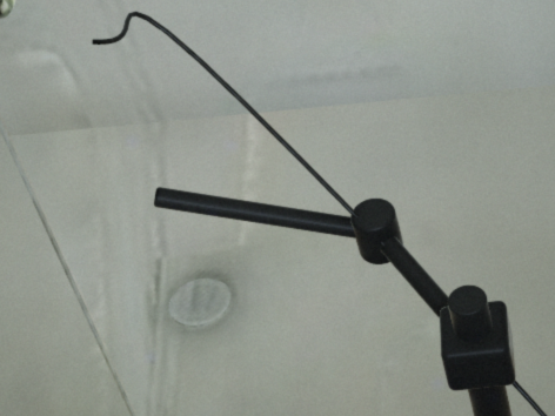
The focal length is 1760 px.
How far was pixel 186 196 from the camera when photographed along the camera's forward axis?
1.530m

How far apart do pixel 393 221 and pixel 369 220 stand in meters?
0.020

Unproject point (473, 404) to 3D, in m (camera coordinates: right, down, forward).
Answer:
(0.167, 0.168, 1.507)

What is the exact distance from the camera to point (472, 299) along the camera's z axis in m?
1.421

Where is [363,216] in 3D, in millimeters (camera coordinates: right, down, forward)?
(75, 8, 1533)

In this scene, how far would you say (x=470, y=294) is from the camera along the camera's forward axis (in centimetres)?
142.4

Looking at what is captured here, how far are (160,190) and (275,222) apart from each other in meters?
0.104

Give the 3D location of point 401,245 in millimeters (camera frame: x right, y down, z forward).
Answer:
(108, 32, 1530)

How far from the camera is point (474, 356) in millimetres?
1431

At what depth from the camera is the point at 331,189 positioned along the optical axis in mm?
1537

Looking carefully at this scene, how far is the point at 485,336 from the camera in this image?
143.5cm

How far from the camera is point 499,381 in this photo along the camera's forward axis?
1.452 m

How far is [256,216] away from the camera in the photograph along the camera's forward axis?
5.034ft

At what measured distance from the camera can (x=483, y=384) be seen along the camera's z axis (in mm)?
1456
